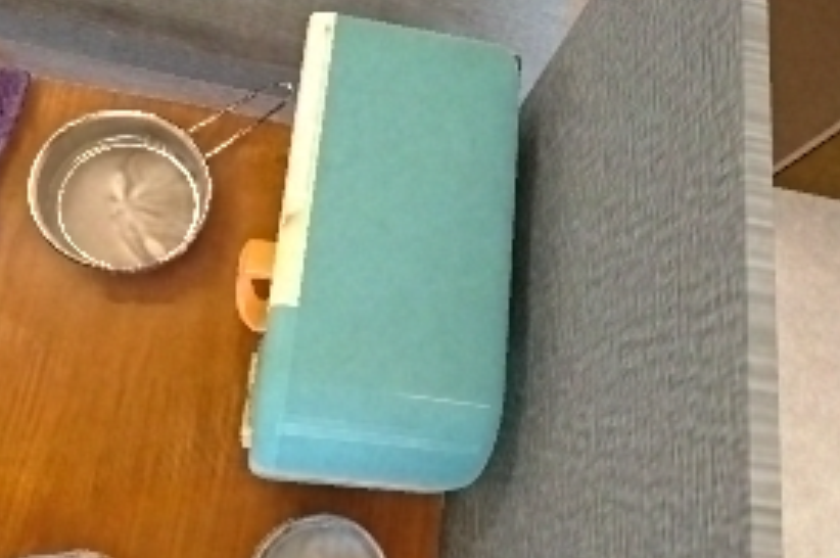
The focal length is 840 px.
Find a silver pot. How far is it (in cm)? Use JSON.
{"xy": [108, 210], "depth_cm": 50.1}
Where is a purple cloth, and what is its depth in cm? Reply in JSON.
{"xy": [4, 96], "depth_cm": 49.8}
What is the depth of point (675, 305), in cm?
25.4
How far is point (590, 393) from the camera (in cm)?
31.1
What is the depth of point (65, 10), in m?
0.591
